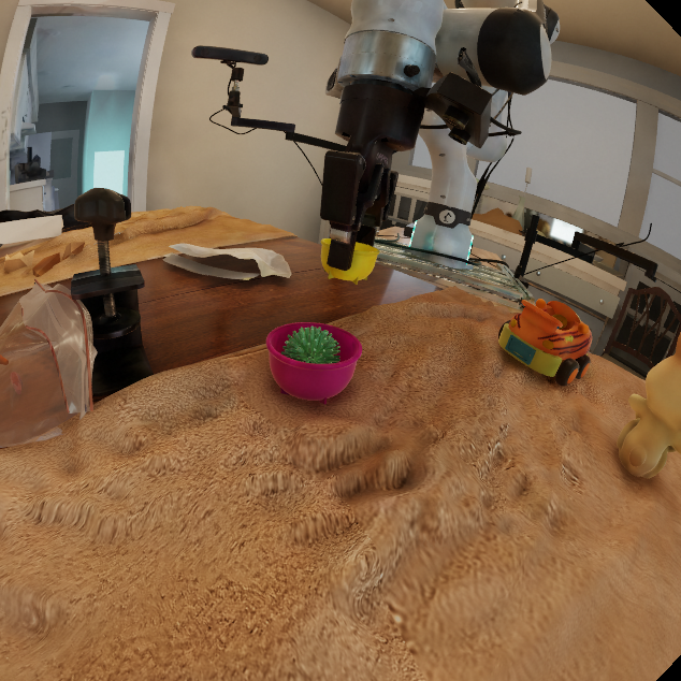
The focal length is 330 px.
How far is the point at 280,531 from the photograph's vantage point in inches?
4.67

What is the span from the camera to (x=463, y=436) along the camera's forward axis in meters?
0.178

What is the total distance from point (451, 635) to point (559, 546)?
0.079 meters

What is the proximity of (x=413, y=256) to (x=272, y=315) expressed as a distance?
567 millimetres

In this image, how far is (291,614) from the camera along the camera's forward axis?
83mm

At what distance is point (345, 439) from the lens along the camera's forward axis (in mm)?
165

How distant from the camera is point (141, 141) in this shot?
1.446 metres

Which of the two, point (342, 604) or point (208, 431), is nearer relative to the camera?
point (342, 604)

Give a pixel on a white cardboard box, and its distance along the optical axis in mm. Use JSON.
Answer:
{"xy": [6, 237], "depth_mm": 311}

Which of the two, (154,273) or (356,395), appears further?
(154,273)

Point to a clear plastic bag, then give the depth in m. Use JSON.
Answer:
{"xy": [34, 394], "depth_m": 0.117}

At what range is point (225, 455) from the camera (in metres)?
0.149

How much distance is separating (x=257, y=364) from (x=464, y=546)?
0.171m

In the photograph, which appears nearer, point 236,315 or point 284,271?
point 236,315

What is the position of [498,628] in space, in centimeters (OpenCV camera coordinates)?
(6.6, 11.3, 8.3)

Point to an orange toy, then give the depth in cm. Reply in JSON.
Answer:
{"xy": [555, 323], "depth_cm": 25.8}

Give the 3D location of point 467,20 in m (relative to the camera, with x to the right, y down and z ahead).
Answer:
(0.130, -0.308, 0.192)

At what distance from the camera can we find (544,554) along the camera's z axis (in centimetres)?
11.5

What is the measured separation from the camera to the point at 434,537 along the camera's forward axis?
126mm

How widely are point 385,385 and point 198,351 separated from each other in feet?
0.477
